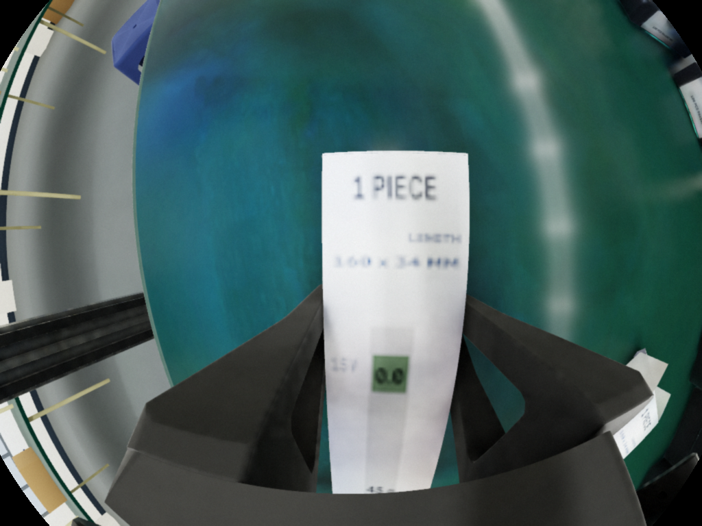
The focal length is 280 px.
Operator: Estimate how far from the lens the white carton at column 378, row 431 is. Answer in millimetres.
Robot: about 84 mm
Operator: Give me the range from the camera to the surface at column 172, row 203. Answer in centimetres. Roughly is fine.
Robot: about 16 cm
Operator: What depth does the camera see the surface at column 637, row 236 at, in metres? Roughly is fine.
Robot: about 0.11 m
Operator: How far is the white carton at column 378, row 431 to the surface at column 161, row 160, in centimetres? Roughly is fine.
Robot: about 21 cm
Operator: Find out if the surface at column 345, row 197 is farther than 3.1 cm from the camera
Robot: yep
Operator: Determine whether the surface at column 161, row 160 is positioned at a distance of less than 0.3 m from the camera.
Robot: yep
